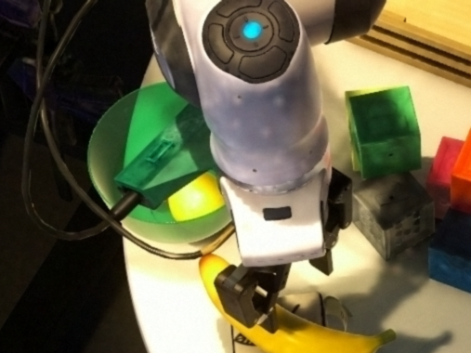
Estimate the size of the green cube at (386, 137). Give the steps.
Real size ≈ 7.4 cm
Endpoints: (377, 91), (393, 173)
Apparent size = √((393 − 377)² + (173 − 91)²) = 84 px
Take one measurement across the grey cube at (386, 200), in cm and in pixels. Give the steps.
Real size ≈ 7.3 cm
Endpoints: (372, 177), (414, 244)
Apparent size = √((414 − 372)² + (244 − 177)²) = 79 px
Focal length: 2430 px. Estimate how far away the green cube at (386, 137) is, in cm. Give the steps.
Depth = focal length × real size / apparent size = 2430 × 7.4 / 84 = 214.1 cm
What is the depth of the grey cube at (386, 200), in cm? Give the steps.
Depth = focal length × real size / apparent size = 2430 × 7.3 / 79 = 224.5 cm
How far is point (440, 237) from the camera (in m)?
2.115
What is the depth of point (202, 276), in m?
2.063
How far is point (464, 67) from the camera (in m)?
2.240
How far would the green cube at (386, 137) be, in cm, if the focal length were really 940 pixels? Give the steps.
Depth = focal length × real size / apparent size = 940 × 7.4 / 84 = 82.8 cm
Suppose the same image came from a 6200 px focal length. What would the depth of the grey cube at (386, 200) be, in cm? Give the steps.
Depth = focal length × real size / apparent size = 6200 × 7.3 / 79 = 572.9 cm
